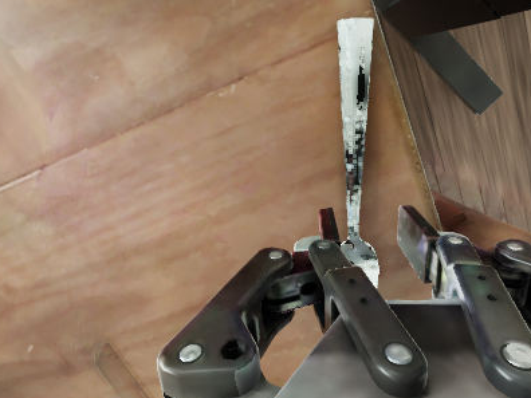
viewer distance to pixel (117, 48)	17.5 centimeters
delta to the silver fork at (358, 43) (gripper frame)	0.4 centimeters left / 8.9 centimeters up / 2.7 centimeters forward
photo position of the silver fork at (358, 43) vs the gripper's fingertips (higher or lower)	Higher
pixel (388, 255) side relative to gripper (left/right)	Right
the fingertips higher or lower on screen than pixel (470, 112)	Lower
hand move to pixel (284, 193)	4.3 centimeters left / 0.5 centimeters up / 3.1 centimeters forward
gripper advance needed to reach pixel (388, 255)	3.0 centimeters
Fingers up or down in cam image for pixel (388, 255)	Down
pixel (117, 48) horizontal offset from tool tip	13.2 centimeters left
